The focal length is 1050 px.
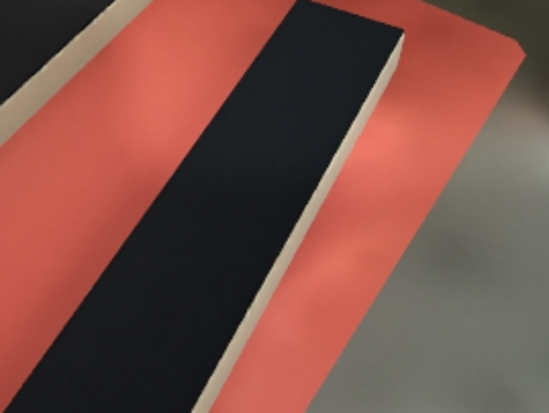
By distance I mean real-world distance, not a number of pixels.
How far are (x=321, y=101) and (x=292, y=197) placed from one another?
0.147 ft

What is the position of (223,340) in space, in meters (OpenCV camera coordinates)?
(-0.013, 0.033, 0.261)

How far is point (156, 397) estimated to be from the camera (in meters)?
0.246

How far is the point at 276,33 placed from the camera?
0.354 meters

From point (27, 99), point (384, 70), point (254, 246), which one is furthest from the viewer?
point (384, 70)

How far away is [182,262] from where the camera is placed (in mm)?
277

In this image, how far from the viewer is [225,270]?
277 mm

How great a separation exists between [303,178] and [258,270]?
1.53 inches

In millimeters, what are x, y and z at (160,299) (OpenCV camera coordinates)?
(-29, 24, 267)

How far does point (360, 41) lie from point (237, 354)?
130 millimetres

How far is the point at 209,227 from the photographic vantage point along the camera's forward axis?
28.7 cm

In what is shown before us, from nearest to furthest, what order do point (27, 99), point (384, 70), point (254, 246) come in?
point (254, 246), point (27, 99), point (384, 70)

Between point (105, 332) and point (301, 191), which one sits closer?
point (105, 332)

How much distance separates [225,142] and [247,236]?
0.038 metres

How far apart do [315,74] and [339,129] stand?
2.7cm

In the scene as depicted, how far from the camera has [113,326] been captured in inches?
10.22

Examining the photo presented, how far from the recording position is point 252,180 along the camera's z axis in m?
0.302

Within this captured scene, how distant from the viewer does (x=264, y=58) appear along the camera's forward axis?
1.127 ft

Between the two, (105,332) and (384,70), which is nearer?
(105,332)

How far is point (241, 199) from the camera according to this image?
296 millimetres

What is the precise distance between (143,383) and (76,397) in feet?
0.054

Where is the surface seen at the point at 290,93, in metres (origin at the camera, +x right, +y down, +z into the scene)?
(0.005, -0.036, 0.332)
